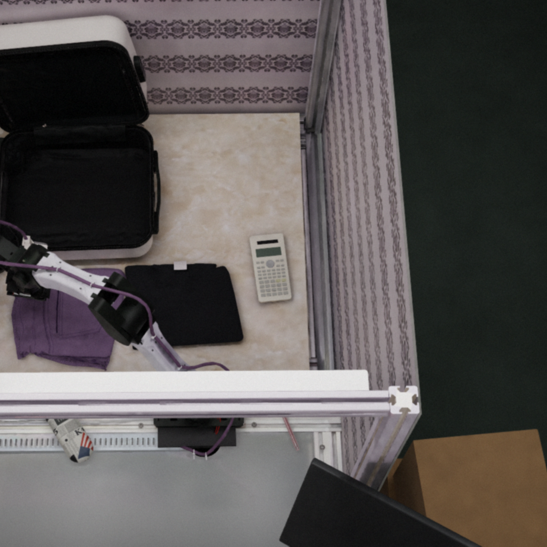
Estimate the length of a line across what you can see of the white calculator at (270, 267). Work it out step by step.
True size ≈ 8.0 cm
Edge pixels: (253, 270), (287, 265)
Size in pixels = √((287 − 253)² + (270 − 265)²) = 34 px
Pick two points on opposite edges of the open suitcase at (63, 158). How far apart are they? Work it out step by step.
True size ≈ 54.6 cm
Edge pixels: (43, 21), (79, 259)
Size in pixels = √((79 − 43)² + (259 − 21)²) = 241 px
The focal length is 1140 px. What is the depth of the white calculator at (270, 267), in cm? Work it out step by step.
Depth = focal length × true size ÷ size in pixels = 1140 × 8.0 ÷ 34 = 268.2 cm
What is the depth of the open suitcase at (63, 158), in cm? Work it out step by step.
Depth = focal length × true size ÷ size in pixels = 1140 × 54.6 ÷ 241 = 258.3 cm
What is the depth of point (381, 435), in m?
1.668
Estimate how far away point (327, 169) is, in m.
2.789
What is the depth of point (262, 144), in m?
2.838
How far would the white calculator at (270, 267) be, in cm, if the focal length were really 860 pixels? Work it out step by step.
Depth = focal length × true size ÷ size in pixels = 860 × 8.0 ÷ 34 = 202.4 cm
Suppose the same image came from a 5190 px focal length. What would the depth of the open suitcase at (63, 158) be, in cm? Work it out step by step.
Depth = focal length × true size ÷ size in pixels = 5190 × 54.6 ÷ 241 = 1175.8 cm
